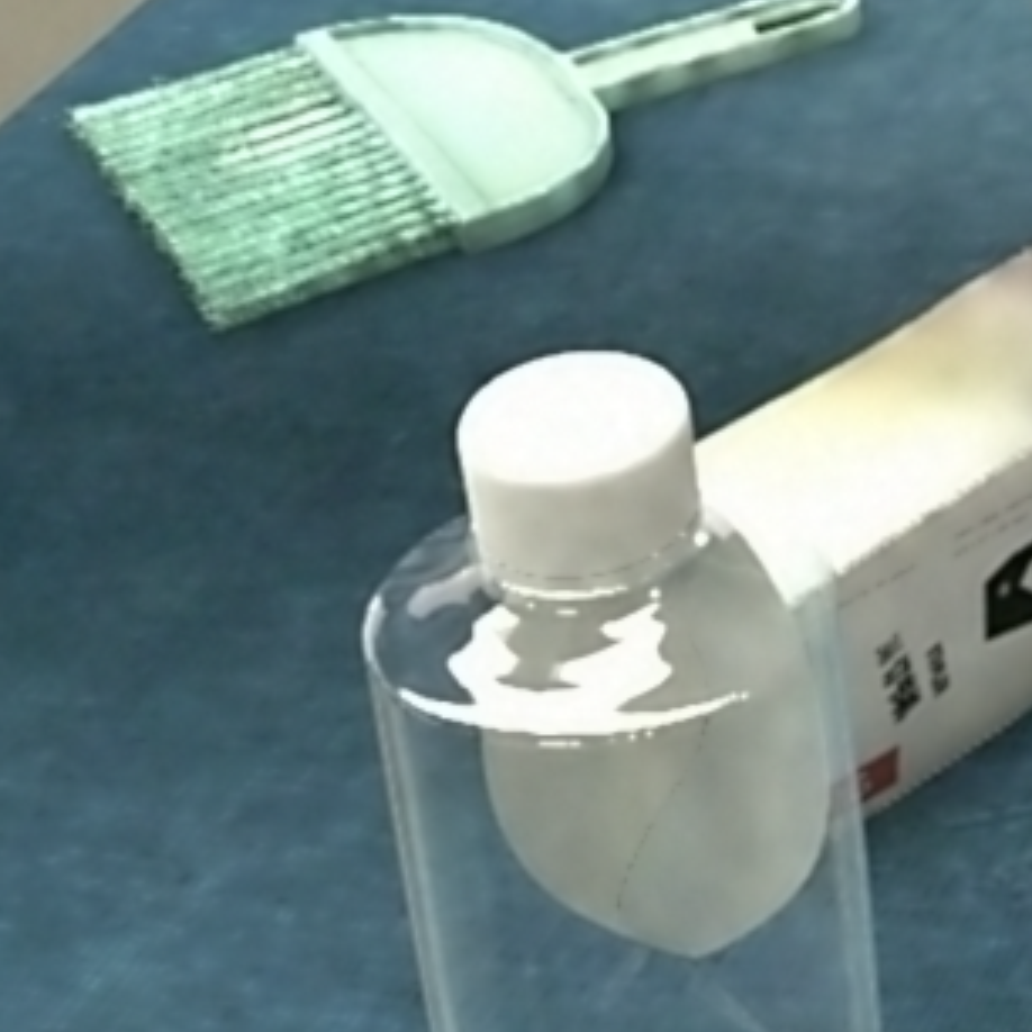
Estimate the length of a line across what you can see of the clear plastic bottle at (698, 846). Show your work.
Physical size ≈ 6.1 cm
Edge pixels: (401, 880), (863, 828)
Size in the image = √((863 - 401)² + (880 - 828)²) = 465 px
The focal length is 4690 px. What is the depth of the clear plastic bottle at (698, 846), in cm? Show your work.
Distance from the camera = focal length · physical size / size in the image = 4690 · 6.1 / 465 = 61.5 cm
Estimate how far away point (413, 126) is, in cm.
116.3
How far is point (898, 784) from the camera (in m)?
0.91
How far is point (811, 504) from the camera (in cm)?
89.8
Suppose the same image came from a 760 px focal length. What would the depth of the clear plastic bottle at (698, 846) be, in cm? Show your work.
Distance from the camera = focal length · physical size / size in the image = 760 · 6.1 / 465 = 10.0 cm
